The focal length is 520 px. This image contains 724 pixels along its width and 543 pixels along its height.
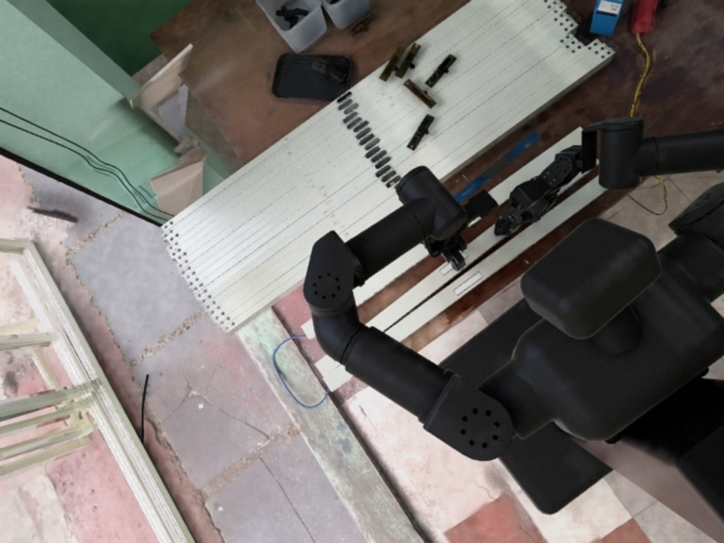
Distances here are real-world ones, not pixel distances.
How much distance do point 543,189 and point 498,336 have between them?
0.821 meters

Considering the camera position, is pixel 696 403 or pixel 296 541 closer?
pixel 696 403

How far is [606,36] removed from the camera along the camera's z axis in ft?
4.294

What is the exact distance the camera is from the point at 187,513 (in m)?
2.396

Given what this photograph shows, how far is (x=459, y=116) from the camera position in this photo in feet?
4.264

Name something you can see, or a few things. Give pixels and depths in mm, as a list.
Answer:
- blue saw blade (529, 142): 1295 mm
- white metal profile (522, 240): 1241 mm

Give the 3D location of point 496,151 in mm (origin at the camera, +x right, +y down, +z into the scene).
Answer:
(340, -304, 1309)

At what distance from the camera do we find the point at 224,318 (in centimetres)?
132.0

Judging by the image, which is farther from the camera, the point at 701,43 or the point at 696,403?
the point at 701,43

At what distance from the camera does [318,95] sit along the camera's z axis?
1422 millimetres

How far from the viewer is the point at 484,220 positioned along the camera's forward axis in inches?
50.59

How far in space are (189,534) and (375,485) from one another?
975 millimetres

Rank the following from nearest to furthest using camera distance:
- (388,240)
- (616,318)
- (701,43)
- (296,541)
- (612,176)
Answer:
(616,318), (388,240), (612,176), (701,43), (296,541)

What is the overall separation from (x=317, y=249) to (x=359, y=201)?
1.620ft

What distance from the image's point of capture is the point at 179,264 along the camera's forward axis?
136.9 cm

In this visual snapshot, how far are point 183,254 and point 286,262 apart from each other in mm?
287

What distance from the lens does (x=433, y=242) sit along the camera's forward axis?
103.3 centimetres

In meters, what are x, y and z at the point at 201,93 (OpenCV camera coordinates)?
(-0.464, -0.513, 1.493)
